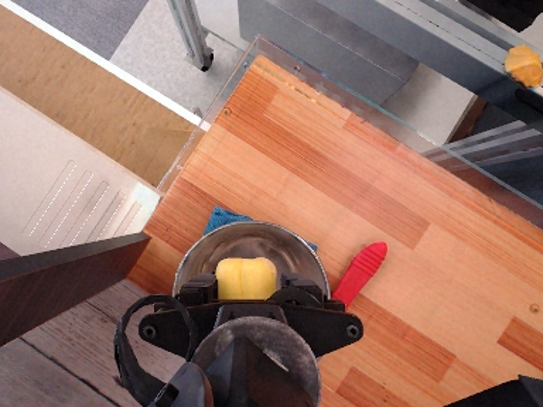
Between pixel (236, 106) and pixel (147, 393), the one more in the foreground is pixel (147, 393).
The fork at (357, 269) sits 0.256m from the camera.
The fork at (357, 269) and pixel (236, 106) sit about 0.187m from each other.
